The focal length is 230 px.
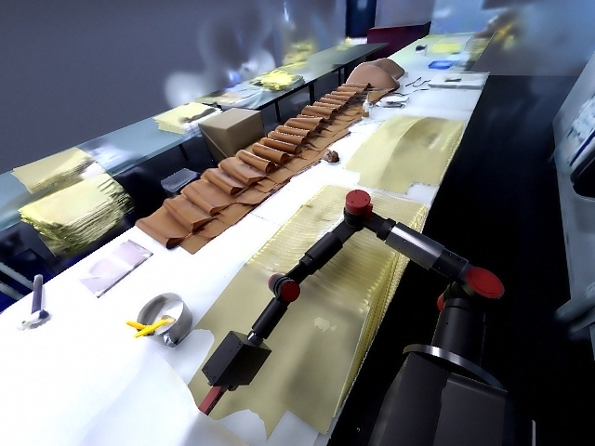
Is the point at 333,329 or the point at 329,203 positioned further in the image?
the point at 329,203

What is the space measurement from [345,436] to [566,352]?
125.6 centimetres

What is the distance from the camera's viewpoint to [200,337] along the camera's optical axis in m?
0.724

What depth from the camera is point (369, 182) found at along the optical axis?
1220 mm

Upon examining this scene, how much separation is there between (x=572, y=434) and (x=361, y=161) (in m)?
1.524

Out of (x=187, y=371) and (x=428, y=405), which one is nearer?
(x=428, y=405)

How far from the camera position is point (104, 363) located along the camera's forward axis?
2.300ft

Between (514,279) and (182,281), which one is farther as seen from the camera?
(514,279)

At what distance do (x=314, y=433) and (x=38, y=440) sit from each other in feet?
2.255

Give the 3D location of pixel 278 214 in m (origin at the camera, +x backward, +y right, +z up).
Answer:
(-1.124, -0.092, 0.042)

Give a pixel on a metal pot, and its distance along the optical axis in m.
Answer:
(153, 312), 0.756 m

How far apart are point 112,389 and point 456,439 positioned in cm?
84.0

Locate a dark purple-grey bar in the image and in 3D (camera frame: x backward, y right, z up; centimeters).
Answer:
(37, 295), at (-89.1, -98.9, -27.8)

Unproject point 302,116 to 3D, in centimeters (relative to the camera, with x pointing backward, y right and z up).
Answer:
(-187.0, 4.1, 85.1)

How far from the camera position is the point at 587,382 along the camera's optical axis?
1094mm

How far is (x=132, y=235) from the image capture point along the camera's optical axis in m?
1.131

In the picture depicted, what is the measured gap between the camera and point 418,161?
1288 millimetres

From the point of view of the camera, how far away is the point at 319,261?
599mm

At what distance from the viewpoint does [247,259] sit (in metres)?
0.936
